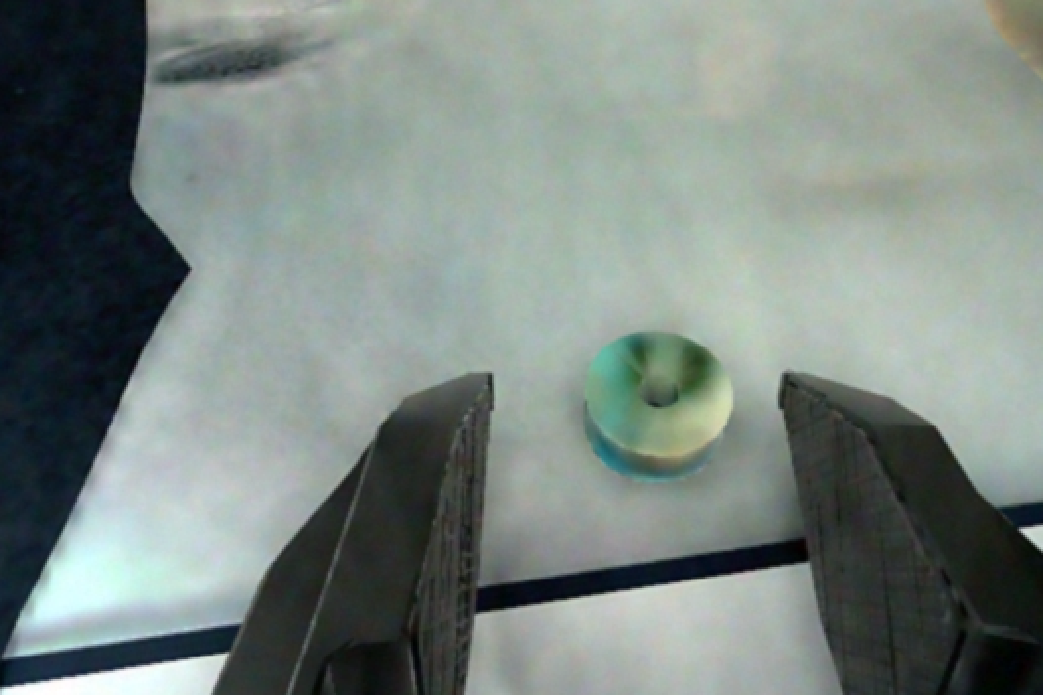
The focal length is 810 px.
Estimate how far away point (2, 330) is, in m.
0.12
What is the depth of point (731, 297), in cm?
13.5
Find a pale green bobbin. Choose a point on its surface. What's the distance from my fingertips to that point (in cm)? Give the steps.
Where the fingertips would meet: at (650, 360), depth ~ 10.9 cm
Pale green bobbin: at (629, 419), depth ~ 10.9 cm
Ahead = object depth - fingertip depth = 10.9 - 10.9 = 0.0 cm
Right of the fingertips ~ -0.3 cm
Down from the fingertips ~ 0.8 cm
Total distance = sqrt(ahead**2 + right**2 + down**2) = sqrt(0.0**2 + (-0.3)**2 + 0.8**2) = 0.9 cm
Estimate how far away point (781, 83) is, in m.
0.17
